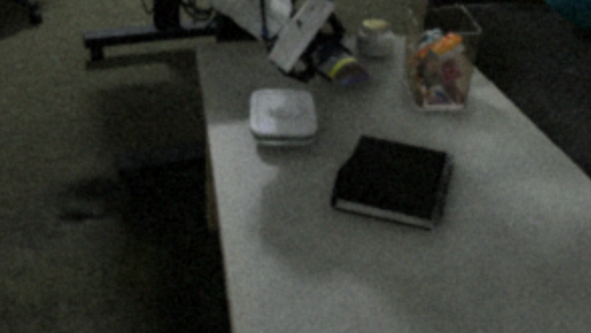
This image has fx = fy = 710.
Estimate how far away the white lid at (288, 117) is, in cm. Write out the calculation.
Actual size: about 10.6 cm
Edges: (250, 117), (316, 117)
Size in pixels = 316 - 250 = 66 px
Distance = focal length * actual size / size in pixels = 710 * 10.6 / 66 = 114.0 cm
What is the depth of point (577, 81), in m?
1.435
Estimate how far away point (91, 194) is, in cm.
178.5
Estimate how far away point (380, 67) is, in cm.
142.2
